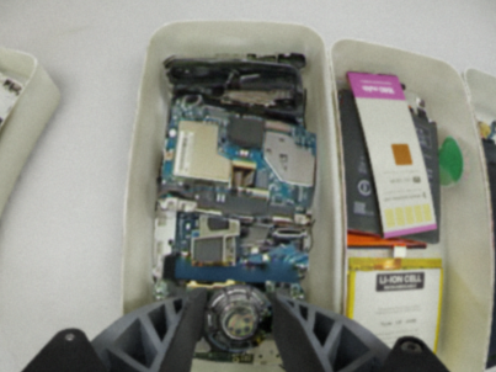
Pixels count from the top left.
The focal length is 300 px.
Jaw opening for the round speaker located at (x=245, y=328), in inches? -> 1.1 in
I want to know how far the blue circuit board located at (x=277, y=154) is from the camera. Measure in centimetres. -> 13.6 cm
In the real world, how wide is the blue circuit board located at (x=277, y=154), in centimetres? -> 5.0 cm
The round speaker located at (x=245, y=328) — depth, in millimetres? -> 107 mm
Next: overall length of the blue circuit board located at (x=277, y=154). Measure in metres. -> 0.072 m
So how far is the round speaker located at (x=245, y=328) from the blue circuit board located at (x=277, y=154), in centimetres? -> 7.8 cm
